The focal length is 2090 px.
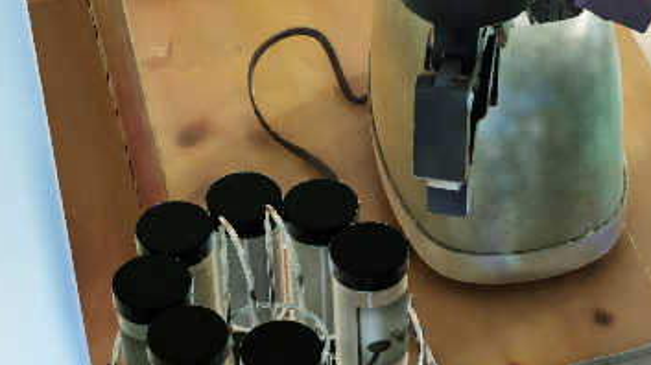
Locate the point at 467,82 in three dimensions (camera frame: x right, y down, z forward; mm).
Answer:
(70, -50, 1032)

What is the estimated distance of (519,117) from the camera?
4.481 ft

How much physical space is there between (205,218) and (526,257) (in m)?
0.323

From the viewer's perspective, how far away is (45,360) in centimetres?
65.1

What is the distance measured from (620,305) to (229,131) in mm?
341

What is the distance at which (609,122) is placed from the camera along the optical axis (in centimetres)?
140.0

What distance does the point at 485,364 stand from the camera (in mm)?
1412

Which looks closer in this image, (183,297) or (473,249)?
(183,297)

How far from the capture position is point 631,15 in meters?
0.986

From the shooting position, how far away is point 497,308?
57.01 inches

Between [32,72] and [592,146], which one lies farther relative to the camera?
[592,146]

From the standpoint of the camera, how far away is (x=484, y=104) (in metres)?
1.073

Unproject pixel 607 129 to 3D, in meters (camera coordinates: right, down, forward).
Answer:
(0.189, -0.035, 1.400)

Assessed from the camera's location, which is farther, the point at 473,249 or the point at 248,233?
the point at 473,249

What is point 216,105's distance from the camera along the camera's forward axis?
1.622 metres

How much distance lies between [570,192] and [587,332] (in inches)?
3.89

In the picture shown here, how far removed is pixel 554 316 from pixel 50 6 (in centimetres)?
53.6
